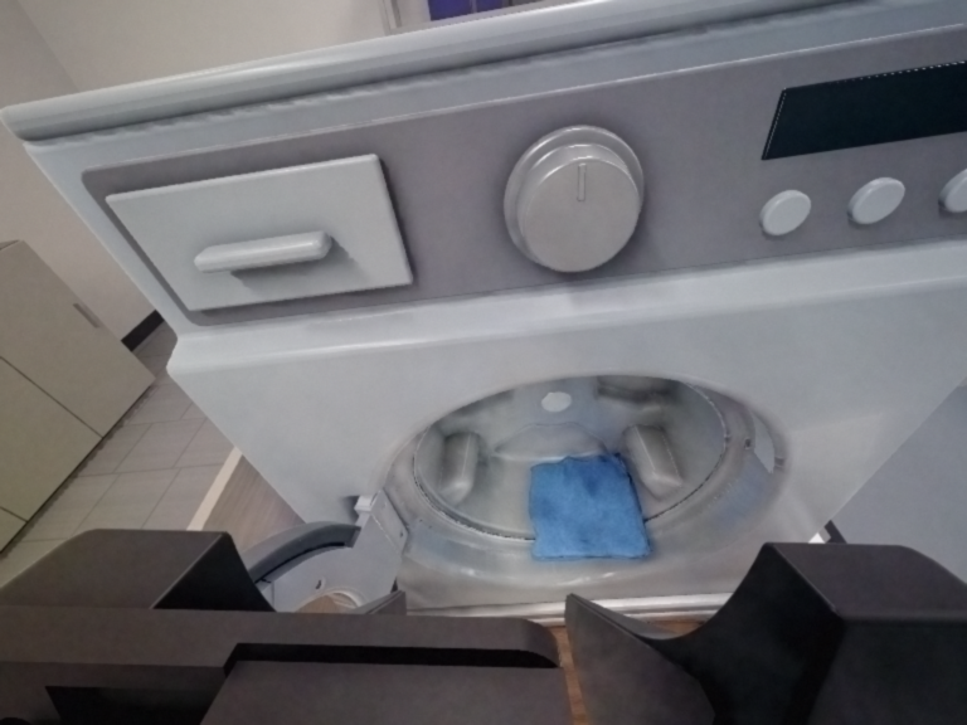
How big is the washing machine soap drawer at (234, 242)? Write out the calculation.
True span: about 10.0 cm
Opposite edges: (148, 256), (395, 218)
Apparent span = sqrt((395 - 148)^2 + (256 - 218)^2) = 250 px
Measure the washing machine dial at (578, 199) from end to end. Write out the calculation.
True span: about 4.5 cm
Opposite edges: (509, 176), (638, 219)
Apparent span = sqrt((638 - 509)^2 + (219 - 176)^2) = 136 px
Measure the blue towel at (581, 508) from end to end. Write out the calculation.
True span: about 10.1 cm
Opposite edges: (528, 512), (640, 504)
Apparent span = sqrt((640 - 528)^2 + (512 - 504)^2) = 112 px
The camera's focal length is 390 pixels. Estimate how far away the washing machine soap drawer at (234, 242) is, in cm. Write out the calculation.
Depth = focal length * true span / apparent span = 390 * 10.0 / 250 = 15.6 cm
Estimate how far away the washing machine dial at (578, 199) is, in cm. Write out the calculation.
Depth = focal length * true span / apparent span = 390 * 4.5 / 136 = 12.9 cm
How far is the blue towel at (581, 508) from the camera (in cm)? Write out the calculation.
Depth = focal length * true span / apparent span = 390 * 10.1 / 112 = 35.2 cm
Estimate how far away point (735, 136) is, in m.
0.130
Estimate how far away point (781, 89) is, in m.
0.121
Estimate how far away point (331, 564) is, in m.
0.217
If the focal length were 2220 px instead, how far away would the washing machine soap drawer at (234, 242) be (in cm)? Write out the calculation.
Depth = focal length * true span / apparent span = 2220 * 10.0 / 250 = 88.8 cm
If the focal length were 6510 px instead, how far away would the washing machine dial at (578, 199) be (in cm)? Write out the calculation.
Depth = focal length * true span / apparent span = 6510 * 4.5 / 136 = 215.4 cm
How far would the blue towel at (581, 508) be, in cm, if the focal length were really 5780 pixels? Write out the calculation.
Depth = focal length * true span / apparent span = 5780 * 10.1 / 112 = 521.2 cm
